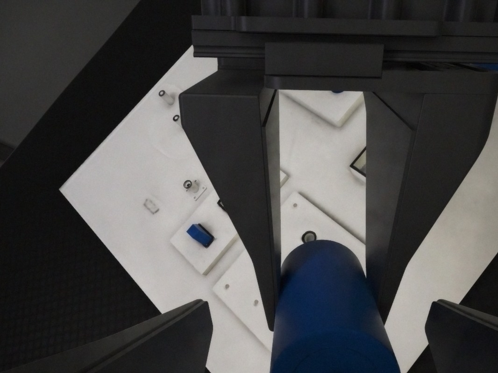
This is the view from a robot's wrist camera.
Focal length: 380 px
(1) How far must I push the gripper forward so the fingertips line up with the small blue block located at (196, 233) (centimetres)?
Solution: 19 cm
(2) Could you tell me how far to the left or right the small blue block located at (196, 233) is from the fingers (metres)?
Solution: 0.09 m to the left
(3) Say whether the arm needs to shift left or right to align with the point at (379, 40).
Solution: right
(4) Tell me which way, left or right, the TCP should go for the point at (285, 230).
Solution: left
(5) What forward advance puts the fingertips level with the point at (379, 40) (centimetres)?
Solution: 4 cm
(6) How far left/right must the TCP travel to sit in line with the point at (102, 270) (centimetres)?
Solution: 20 cm to the left
